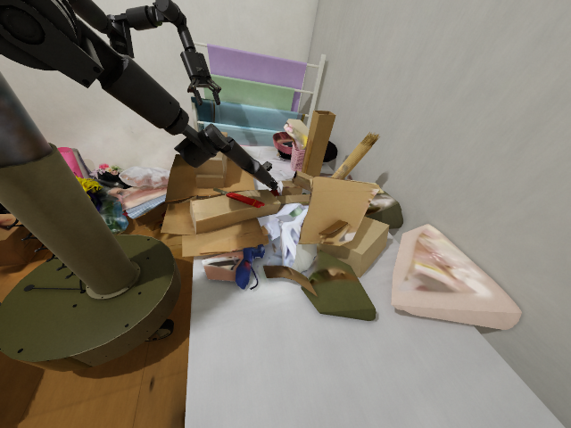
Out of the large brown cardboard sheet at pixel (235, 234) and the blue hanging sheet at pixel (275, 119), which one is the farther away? The blue hanging sheet
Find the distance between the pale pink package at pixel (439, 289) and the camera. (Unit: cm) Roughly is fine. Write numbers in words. Forty-nine centimetres
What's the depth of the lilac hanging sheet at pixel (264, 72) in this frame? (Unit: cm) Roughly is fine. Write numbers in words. One hundred nineteen centimetres
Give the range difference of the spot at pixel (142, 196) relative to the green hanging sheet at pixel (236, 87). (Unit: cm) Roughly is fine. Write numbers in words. Twenty-two centimetres
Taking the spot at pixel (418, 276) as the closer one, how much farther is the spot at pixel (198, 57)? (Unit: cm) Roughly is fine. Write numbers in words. Thirty-one centimetres
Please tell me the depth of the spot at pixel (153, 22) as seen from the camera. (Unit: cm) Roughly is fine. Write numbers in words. Seventy-eight centimetres
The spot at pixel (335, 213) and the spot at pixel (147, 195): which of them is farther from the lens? The spot at pixel (147, 195)
